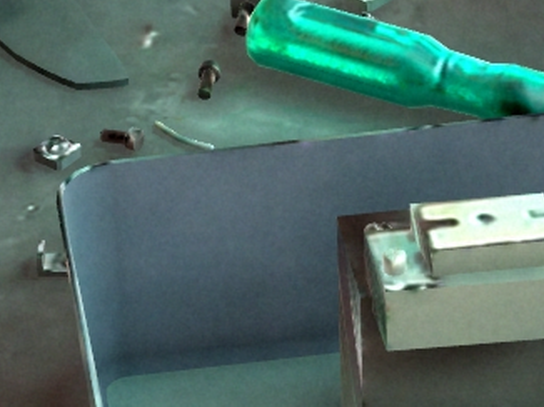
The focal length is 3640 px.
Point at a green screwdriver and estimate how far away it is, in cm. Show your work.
Location: (294, 37)
Endpoints: (412, 108), (432, 38)
Apparent span = sqrt((432 - 412)^2 + (108 - 38)^2) = 73 px
Physical span ≈ 1.9 cm
Depth = focal length * physical span / apparent span = 3640 * 1.9 / 73 = 94.7 cm
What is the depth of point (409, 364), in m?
0.790
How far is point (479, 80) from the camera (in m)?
0.934
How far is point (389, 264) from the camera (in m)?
0.766
